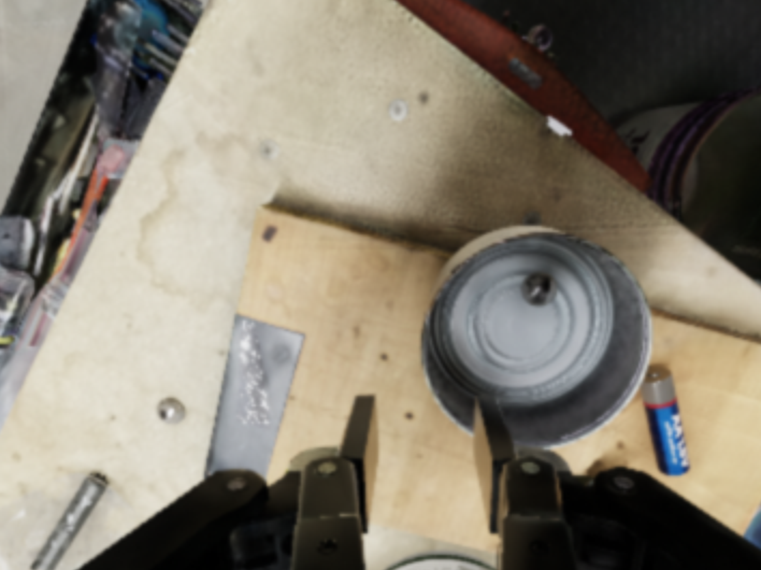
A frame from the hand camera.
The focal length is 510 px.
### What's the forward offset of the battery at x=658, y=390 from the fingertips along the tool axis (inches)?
About 2.2 in.

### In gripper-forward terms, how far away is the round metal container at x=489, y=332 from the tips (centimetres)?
About 6.7 cm.

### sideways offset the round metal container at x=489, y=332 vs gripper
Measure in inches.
Right by 1.1 in.

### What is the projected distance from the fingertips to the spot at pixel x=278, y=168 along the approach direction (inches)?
About 3.6 in.

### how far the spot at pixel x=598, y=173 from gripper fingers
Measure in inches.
About 5.4 in.

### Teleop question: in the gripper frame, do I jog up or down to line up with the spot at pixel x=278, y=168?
Up.

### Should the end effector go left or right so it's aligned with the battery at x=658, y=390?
Right.

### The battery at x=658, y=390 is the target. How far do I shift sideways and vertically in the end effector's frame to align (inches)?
Right by 3.9 in / down by 0.6 in.

